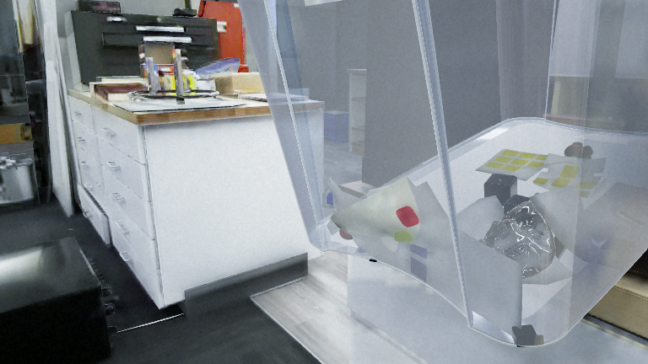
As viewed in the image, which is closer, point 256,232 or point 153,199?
point 153,199

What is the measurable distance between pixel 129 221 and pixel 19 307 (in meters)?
0.604

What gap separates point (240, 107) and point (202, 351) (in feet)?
3.088

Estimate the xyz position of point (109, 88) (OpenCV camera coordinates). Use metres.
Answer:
(-0.908, -0.394, 1.850)

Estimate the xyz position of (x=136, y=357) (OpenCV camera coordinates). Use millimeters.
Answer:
(-667, 625, 1555)

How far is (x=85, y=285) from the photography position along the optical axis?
4.824 ft

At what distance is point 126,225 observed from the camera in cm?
195.3

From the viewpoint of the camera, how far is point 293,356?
62.27 inches

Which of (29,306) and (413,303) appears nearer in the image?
(413,303)

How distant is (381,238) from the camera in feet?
1.123

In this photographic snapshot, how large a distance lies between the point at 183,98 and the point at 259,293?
0.930 meters

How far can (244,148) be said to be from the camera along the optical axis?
182.0 centimetres

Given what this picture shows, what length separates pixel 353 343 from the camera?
660 mm

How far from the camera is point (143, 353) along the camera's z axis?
5.188 feet

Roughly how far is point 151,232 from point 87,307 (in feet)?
1.098

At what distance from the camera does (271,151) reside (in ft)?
6.240

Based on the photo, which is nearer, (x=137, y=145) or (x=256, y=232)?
(x=137, y=145)

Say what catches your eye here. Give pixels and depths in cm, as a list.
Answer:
- white tray (145, 106): 170.5 cm
